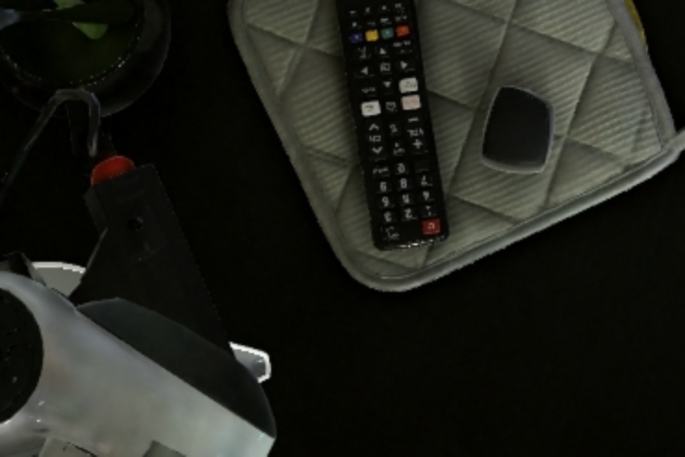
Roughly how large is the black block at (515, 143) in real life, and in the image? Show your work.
Actual size ≈ 4.8 cm
Edges: (508, 172), (529, 91)
Size in pixels = √((529 - 508)² + (172 - 91)²) = 84 px
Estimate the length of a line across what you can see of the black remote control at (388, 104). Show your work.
Actual size ≈ 4.5 cm
Edges: (351, 110), (428, 99)
Size in pixels = √((428 - 351)² + (110 - 99)²) = 78 px
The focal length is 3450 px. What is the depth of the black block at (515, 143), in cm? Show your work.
Distance = focal length × actual size / size in pixels = 3450 × 4.8 / 84 = 197.1 cm
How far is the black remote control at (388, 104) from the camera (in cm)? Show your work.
Distance = focal length × actual size / size in pixels = 3450 × 4.5 / 78 = 199.0 cm
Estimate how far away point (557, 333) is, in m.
1.990
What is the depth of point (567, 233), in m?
1.997
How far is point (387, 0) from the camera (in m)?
1.975
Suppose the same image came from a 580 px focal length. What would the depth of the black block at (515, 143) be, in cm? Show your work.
Distance = focal length × actual size / size in pixels = 580 × 4.8 / 84 = 33.1 cm
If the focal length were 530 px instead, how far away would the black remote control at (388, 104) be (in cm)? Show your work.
Distance = focal length × actual size / size in pixels = 530 × 4.5 / 78 = 30.6 cm
